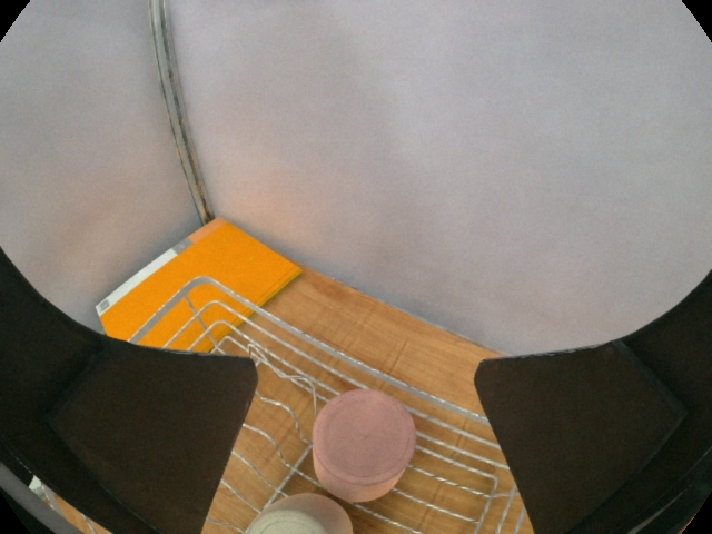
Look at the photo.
1. What's the camera's distance to the white dish rack at (177, 295)?
27.1 centimeters
2. the depth at the pink cup at (382, 445)?
14.3 centimeters
3. The spot at pixel (96, 101) to the white dish rack at (177, 295), how far?
35.9 centimeters
4. Which is nearer to the camera, would you say: the spot at pixel (189, 265) or the spot at pixel (621, 340)?
the spot at pixel (621, 340)
